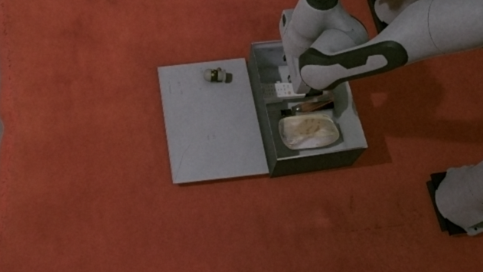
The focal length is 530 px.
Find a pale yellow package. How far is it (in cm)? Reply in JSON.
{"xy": [324, 130], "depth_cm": 141.3}
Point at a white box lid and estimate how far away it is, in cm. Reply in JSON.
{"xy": [212, 122], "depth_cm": 141.5}
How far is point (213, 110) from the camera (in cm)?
143.1
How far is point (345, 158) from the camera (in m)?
1.377
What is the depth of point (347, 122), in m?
1.427
